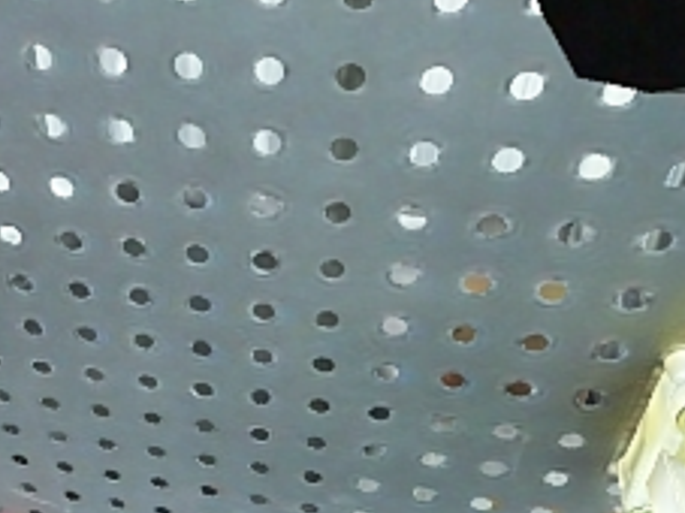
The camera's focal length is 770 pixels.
What is the Euclidean distance between the surface at (34,426) and the surface at (674,433)?
Answer: 6.8 inches.
Checking: how far is the surface at (55,16) from my camera right now?
Answer: 5.7 inches.
depth from camera for the surface at (125,306)
Answer: 7.6 inches.
Please estimate how far the surface at (55,16) lies from the surface at (324,82).
Answer: 2.2 inches.
